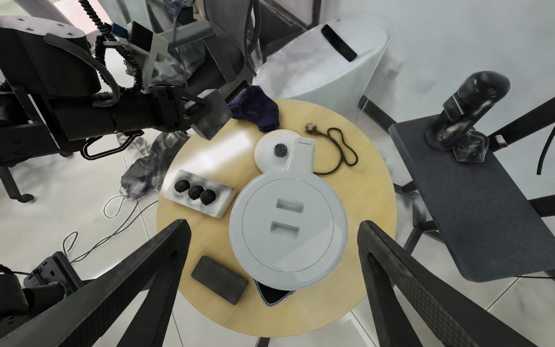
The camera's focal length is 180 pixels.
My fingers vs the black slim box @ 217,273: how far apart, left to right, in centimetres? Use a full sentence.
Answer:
The left-right offset of the black slim box with respect to the end effector is 12.6 cm left.
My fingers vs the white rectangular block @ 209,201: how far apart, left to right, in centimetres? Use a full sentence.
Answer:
The left-right offset of the white rectangular block with respect to the end effector is 15.8 cm left.
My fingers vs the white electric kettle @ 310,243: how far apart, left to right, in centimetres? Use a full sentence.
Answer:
The left-right offset of the white electric kettle @ 310,243 with respect to the end effector is 3.5 cm right.
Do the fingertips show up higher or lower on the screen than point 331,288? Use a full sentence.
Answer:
The fingertips are higher in the 2D image.
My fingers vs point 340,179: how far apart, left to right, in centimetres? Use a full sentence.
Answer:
The left-right offset of point 340,179 with respect to the end effector is 15.9 cm right.
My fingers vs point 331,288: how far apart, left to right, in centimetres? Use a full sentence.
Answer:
The left-right offset of point 331,288 with respect to the end effector is 11.1 cm right.
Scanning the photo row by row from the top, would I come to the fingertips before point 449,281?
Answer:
Yes.
